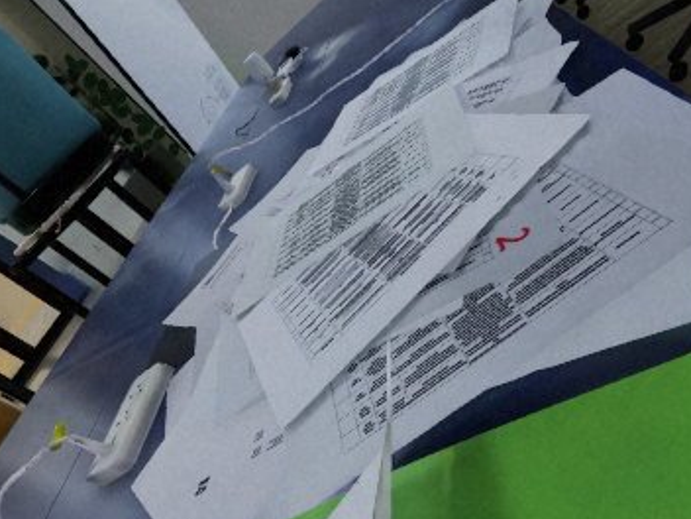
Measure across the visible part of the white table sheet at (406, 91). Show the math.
True span ≈ 32.6 cm
Opposite edges: (318, 153), (514, 17)
Span in the image = √((514 − 318)² + (153 − 17)²) = 239 px
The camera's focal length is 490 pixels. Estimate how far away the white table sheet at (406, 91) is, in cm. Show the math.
Depth = focal length × true span ÷ span in the image = 490 × 32.6 ÷ 239 = 66.8 cm
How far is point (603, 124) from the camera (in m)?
0.361
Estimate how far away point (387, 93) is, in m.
0.750
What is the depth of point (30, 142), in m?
1.350
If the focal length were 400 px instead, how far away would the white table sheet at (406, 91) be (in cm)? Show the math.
Depth = focal length × true span ÷ span in the image = 400 × 32.6 ÷ 239 = 54.6 cm
